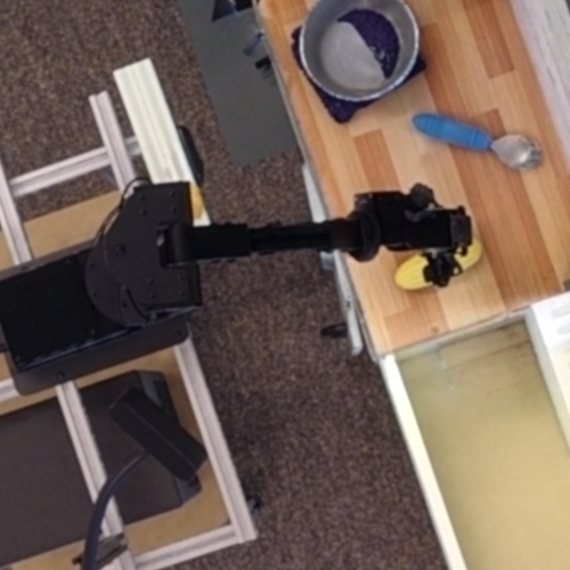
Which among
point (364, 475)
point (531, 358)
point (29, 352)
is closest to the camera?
point (29, 352)

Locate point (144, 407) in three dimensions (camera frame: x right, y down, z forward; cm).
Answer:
(-11.4, 9.9, 141.0)

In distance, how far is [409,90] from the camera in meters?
1.786

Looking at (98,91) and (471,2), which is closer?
(471,2)

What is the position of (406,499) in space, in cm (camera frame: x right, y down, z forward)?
(15.8, 28.1, 228.3)

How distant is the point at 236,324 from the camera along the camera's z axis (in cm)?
230.3

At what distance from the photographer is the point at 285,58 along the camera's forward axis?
1.792 m

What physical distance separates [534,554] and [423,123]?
468mm

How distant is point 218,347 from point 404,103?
61.7 centimetres

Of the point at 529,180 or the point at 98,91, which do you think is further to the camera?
the point at 98,91

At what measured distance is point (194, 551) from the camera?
1.796 meters

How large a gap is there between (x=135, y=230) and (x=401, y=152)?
0.473 meters

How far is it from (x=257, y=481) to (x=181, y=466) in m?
0.890

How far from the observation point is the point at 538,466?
73.10 inches

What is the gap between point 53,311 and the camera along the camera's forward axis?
67.66 inches

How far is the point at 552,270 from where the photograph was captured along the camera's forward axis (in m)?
1.771

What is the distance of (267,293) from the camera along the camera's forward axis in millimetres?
2304

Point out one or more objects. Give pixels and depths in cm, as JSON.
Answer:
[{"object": "silver metal bowl", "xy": [348, 67], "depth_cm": 178.1}, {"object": "spoon", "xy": [514, 152], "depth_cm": 177.7}, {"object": "purple towel", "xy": [366, 24], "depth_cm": 178.2}]
